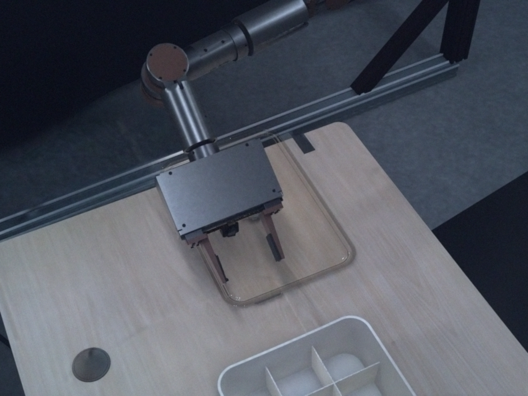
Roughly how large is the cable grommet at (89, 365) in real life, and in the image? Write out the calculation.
Real span ≈ 5.0 cm
Edges: (75, 376), (107, 352)
Span in the image = sqrt((107 - 75)^2 + (376 - 352)^2) = 40 px
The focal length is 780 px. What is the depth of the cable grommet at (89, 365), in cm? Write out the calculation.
Depth = focal length * real span / span in the image = 780 * 5.0 / 40 = 97.5 cm
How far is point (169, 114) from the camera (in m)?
1.01
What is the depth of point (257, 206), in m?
1.00
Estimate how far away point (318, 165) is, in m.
1.23
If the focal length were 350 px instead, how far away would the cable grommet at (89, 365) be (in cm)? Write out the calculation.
Depth = focal length * real span / span in the image = 350 * 5.0 / 40 = 43.8 cm
